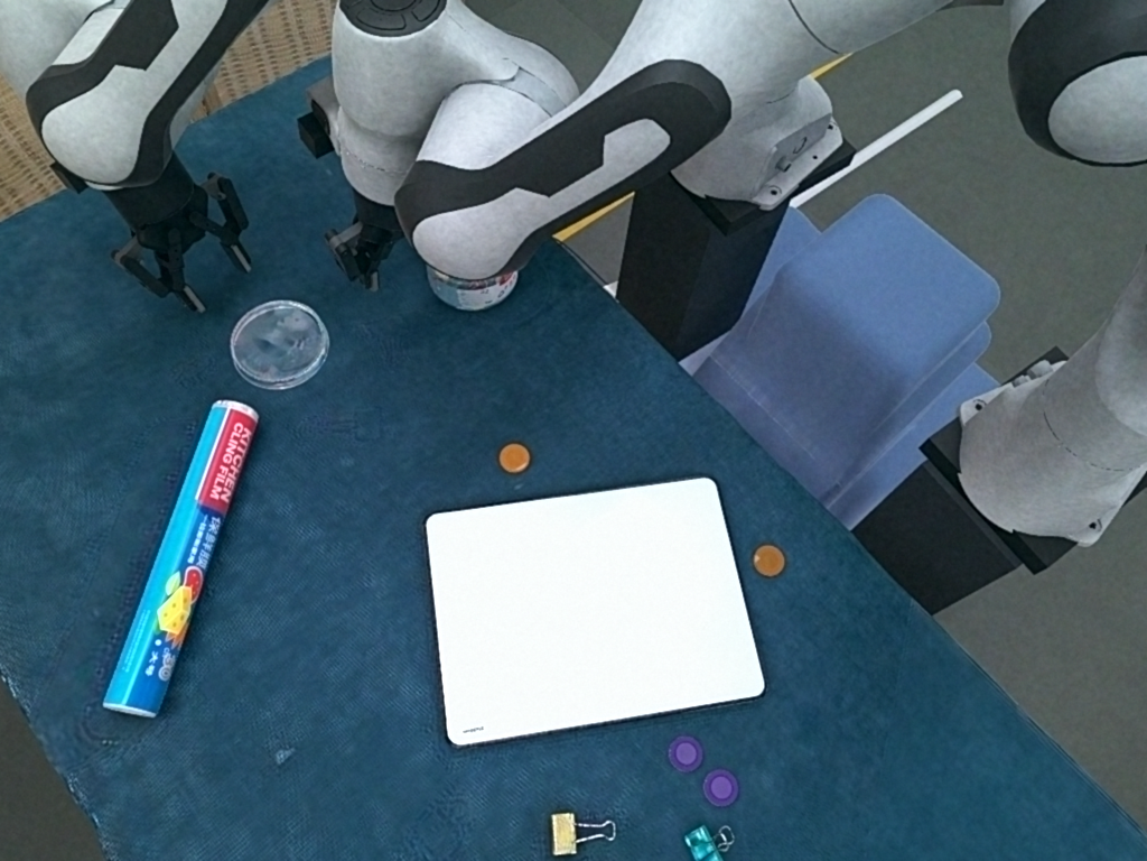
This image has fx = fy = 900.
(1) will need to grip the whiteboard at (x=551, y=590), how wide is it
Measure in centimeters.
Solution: 30.5 centimeters
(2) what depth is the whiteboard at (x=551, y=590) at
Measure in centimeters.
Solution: 87.8 centimeters
